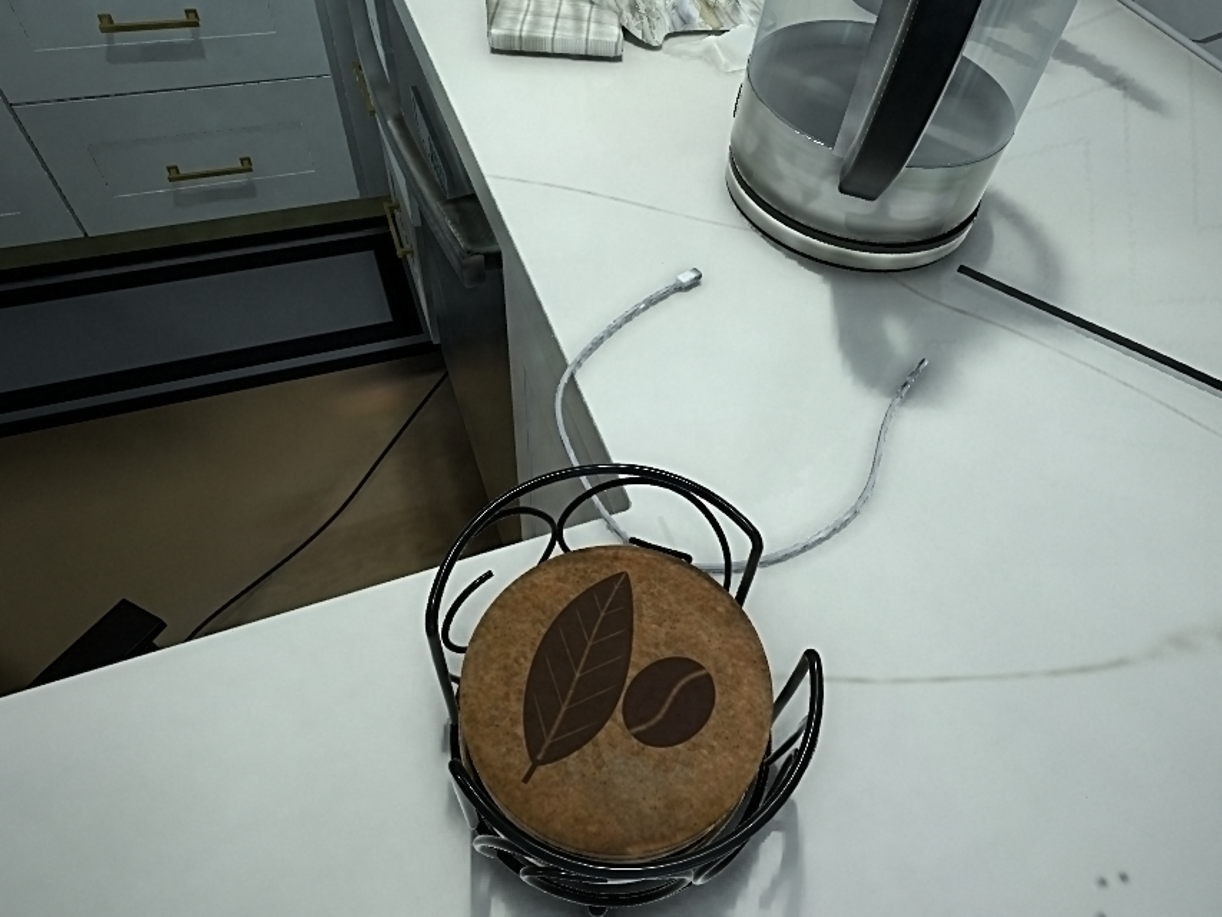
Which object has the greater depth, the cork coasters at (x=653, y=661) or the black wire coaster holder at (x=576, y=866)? The cork coasters
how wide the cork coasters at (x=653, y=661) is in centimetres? Around 9.7 cm
